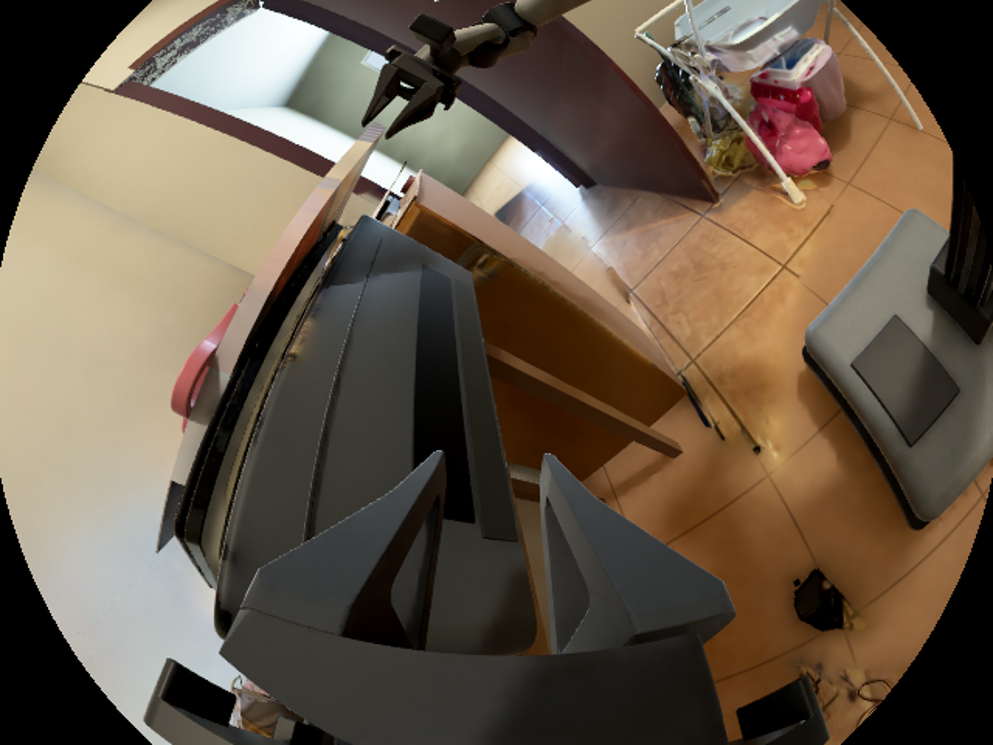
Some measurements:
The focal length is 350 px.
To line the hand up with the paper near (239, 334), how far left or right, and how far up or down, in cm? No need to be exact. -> 15 cm to the left, 3 cm up
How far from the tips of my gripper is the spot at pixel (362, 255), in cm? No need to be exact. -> 25 cm
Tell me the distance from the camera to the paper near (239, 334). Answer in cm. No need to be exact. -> 17 cm
